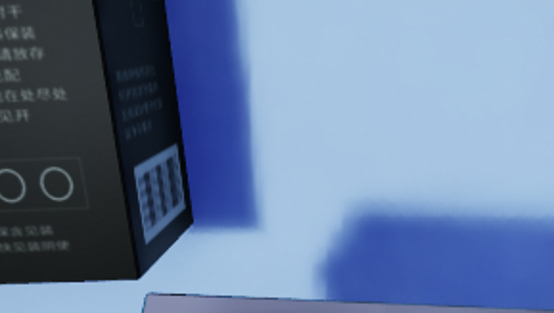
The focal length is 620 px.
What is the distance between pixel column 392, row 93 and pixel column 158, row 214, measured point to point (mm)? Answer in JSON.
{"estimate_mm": 63}
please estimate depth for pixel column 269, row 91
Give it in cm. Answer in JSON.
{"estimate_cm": 16.0}
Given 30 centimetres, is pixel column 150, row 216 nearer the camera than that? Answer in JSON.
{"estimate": true}
